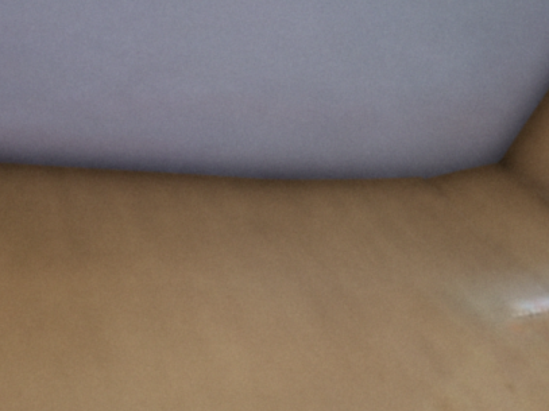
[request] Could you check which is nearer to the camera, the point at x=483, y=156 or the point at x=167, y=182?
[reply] point at x=167, y=182
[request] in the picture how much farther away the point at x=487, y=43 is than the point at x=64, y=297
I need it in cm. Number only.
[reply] 6
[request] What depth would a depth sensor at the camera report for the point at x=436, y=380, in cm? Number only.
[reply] 10
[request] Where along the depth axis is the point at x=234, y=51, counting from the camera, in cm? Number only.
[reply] 13
